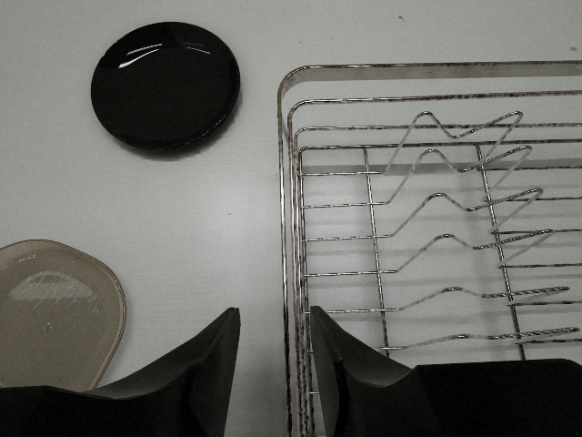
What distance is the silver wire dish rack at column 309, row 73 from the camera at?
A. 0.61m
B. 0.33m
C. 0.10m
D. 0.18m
D
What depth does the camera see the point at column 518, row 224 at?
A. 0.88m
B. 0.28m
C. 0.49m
B
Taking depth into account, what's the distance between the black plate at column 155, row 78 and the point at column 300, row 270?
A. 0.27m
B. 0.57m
A
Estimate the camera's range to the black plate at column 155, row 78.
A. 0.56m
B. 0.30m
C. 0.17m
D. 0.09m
B
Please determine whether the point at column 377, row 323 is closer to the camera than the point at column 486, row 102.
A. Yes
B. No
A
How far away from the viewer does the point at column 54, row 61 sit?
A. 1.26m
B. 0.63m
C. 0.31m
C
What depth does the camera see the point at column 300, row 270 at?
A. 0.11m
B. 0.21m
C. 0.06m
B
